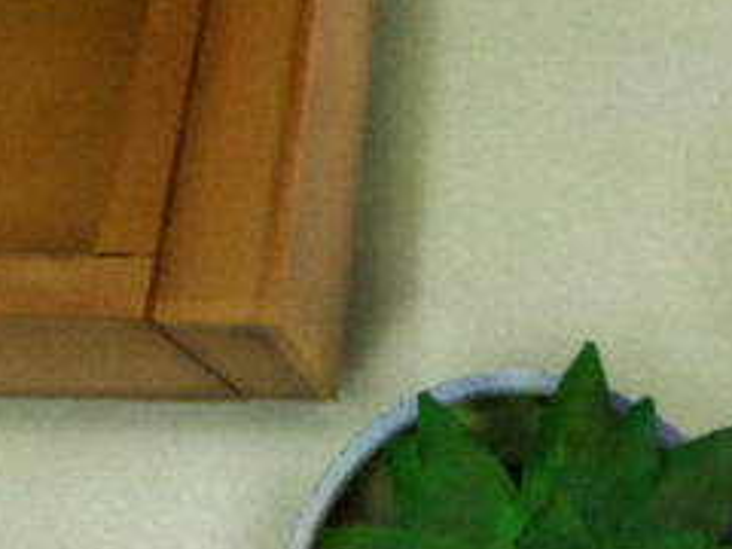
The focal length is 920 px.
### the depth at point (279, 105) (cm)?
About 12.2 cm.

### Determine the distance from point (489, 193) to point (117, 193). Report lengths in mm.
About 71 mm apart.

